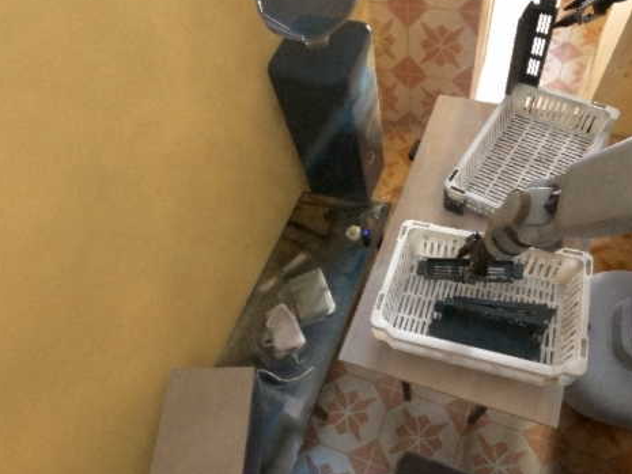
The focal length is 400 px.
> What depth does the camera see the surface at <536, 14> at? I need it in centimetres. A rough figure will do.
Somewhere near 104 centimetres.
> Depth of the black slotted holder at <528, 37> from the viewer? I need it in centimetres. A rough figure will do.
The black slotted holder at <528, 37> sits about 108 centimetres away.
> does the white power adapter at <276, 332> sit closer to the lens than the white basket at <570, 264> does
No.
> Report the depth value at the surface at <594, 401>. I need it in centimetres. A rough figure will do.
114 centimetres.
